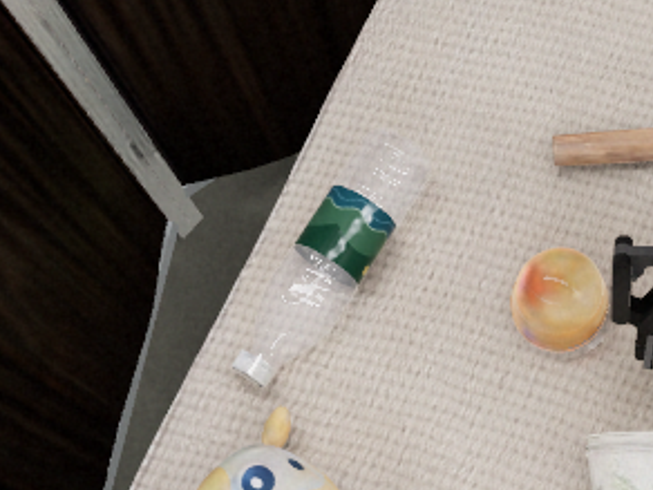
**Camera distance of the spot at pixel [613, 423]?**
99.2 centimeters

**Work out how far the clear plastic bottle at pixel [358, 215] is from the camera's viewpoint.**
102.4 centimeters

**For the spot at pixel [600, 377] and the spot at pixel [244, 153], which is farther from the camera?**
The spot at pixel [244, 153]

